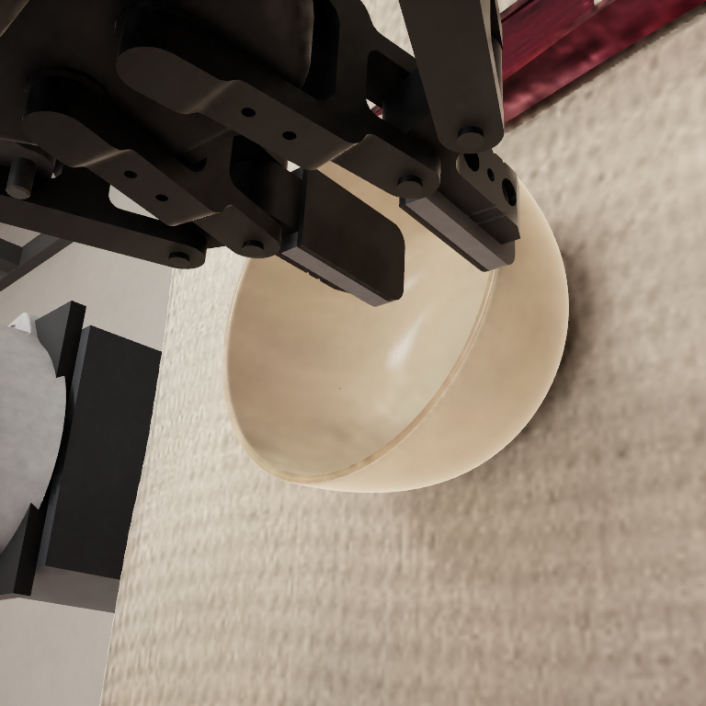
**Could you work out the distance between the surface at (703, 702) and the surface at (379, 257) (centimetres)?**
13.3 centimeters

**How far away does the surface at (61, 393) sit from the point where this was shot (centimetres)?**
53.5 centimeters

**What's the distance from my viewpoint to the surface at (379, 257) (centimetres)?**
23.6 centimeters

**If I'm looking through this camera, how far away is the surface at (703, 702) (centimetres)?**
22.8 centimeters

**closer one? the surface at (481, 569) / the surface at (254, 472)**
the surface at (481, 569)

